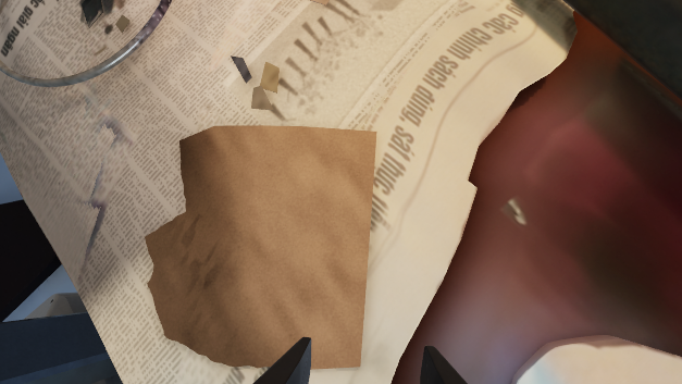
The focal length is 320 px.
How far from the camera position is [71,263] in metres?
0.257

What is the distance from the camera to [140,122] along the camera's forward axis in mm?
260

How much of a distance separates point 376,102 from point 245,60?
114 mm

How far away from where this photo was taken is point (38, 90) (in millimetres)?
300

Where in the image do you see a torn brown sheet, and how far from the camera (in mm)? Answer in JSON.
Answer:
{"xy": [294, 276], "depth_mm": 206}

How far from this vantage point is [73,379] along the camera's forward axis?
0.644m

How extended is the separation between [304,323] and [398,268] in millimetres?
69

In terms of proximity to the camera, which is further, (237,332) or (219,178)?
(219,178)

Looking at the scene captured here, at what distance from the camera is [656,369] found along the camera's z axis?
162 millimetres

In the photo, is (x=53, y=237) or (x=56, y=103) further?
(x=56, y=103)

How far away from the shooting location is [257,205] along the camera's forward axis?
21.9 centimetres

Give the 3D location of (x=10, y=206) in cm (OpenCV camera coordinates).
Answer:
(-142.0, 6.1, 136.8)

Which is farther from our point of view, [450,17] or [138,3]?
[138,3]

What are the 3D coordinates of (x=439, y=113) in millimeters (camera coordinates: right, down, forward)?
(67, -53, 213)

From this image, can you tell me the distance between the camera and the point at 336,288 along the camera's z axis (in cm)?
20.0

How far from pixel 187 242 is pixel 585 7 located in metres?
0.309

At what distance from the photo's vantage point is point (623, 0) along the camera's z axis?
18.0 cm
